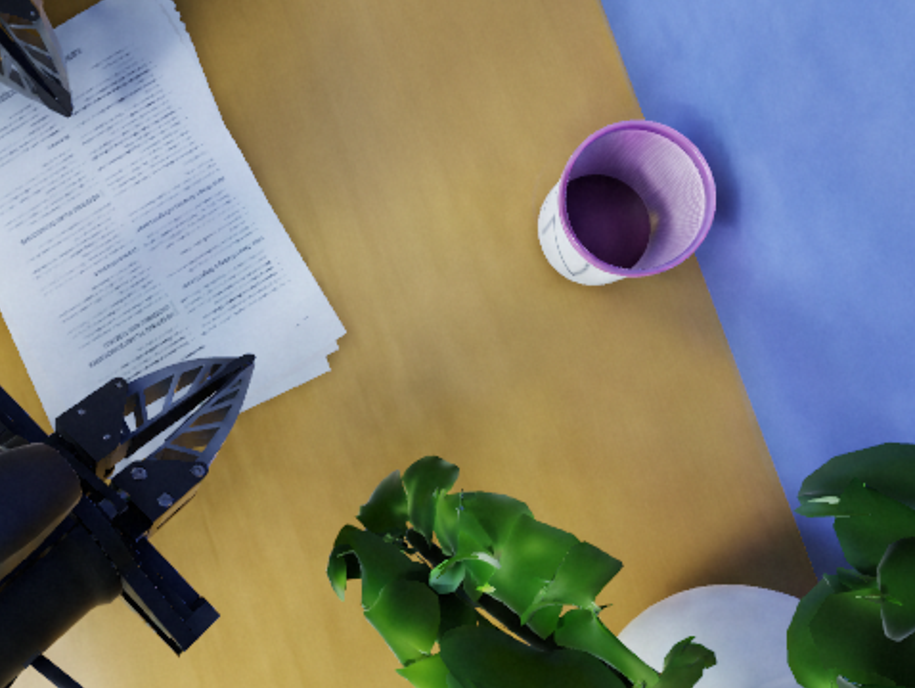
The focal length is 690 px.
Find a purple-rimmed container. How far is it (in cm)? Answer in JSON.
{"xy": [649, 223], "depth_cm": 47.9}
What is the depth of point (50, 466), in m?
0.218
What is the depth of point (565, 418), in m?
0.481
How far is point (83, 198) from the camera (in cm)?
49.2
